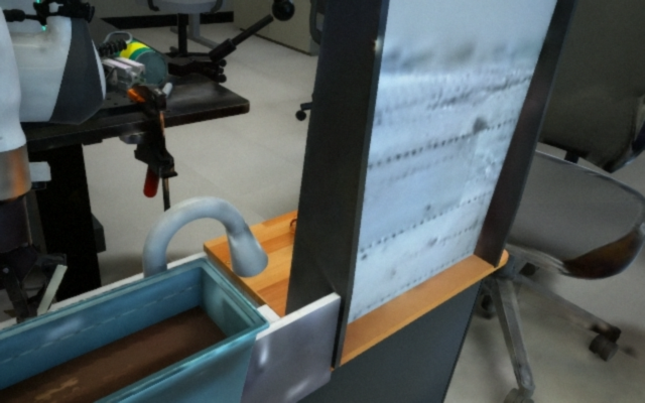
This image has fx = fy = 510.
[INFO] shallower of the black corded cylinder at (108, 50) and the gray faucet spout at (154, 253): the gray faucet spout
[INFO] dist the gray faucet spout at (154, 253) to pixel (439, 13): 34 cm
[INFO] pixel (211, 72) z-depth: 99 cm
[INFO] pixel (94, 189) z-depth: 197 cm
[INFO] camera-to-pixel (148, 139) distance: 78 cm
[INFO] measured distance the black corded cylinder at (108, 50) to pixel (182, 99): 14 cm
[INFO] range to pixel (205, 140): 247 cm
